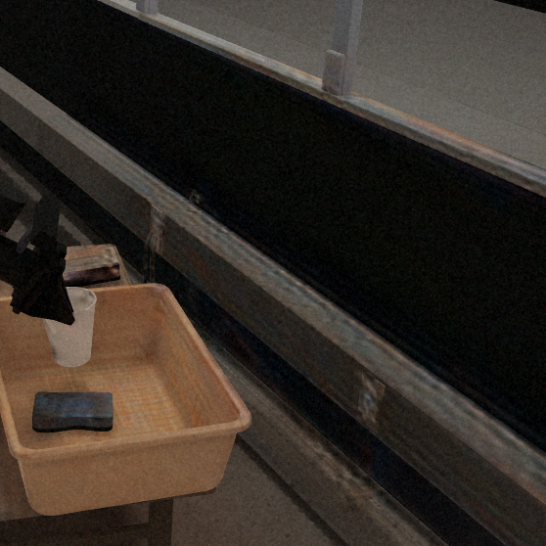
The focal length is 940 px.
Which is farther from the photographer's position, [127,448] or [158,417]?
[158,417]

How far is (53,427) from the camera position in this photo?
4.383 feet

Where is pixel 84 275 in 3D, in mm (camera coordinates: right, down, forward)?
(-354, 5, 1755)

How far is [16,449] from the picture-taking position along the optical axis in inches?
43.43

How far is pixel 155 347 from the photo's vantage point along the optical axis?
1.527m

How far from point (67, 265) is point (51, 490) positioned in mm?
683

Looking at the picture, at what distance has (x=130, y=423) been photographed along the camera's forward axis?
1.380 m

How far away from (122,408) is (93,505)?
240 millimetres

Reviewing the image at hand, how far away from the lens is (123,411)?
1.405 m

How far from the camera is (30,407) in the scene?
139.1 centimetres

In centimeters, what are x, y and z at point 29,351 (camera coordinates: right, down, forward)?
(-38.3, 12.4, 147.0)

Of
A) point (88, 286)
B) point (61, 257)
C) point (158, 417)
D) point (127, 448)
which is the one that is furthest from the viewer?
point (88, 286)

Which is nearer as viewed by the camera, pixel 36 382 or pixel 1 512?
pixel 1 512

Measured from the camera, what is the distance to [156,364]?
4.973ft

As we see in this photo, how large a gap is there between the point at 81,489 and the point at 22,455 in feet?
0.349

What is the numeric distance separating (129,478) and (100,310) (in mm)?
378

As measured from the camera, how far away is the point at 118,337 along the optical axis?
151.9 cm
